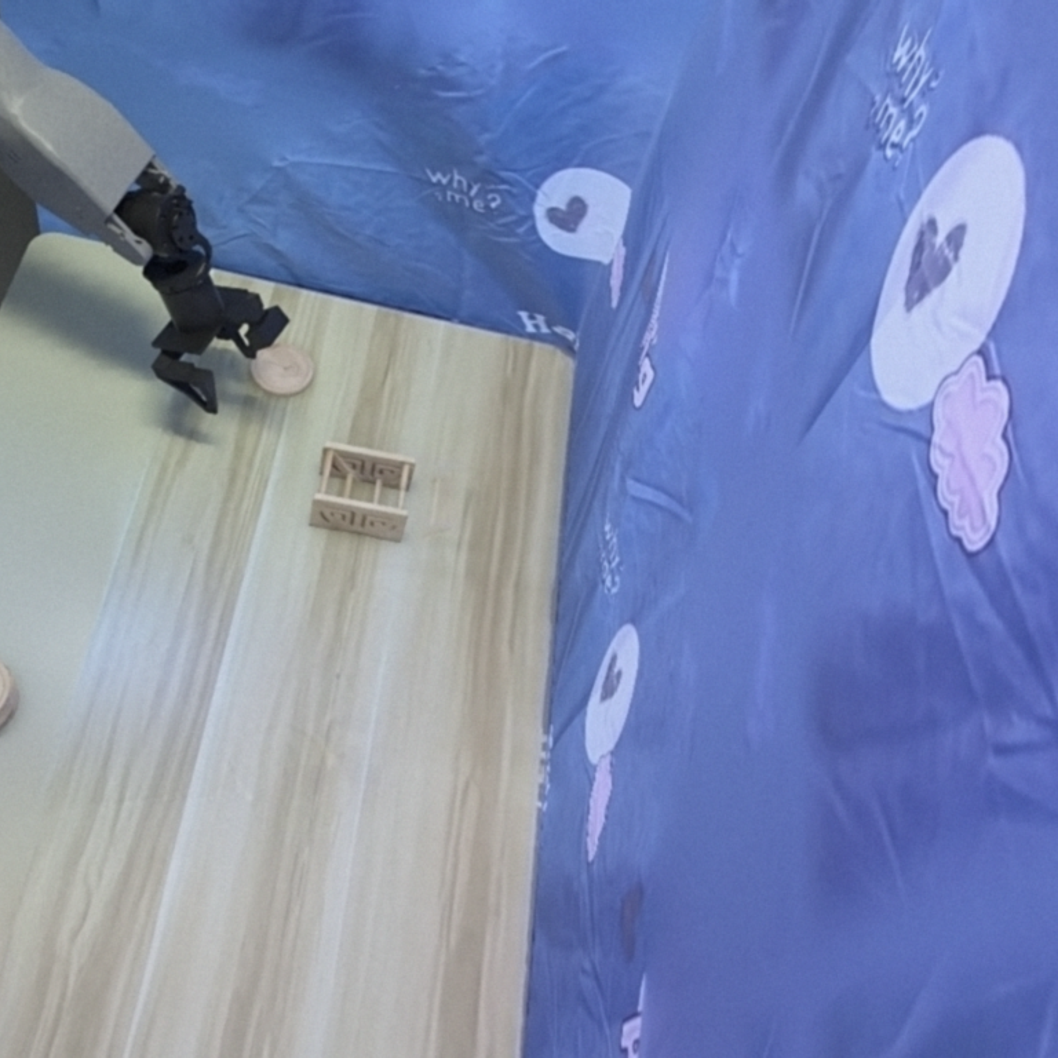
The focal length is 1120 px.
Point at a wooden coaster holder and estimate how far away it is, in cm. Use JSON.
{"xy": [345, 460], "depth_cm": 129.7}
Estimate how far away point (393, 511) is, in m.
1.248
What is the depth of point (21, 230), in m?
2.405
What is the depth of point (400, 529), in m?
1.273
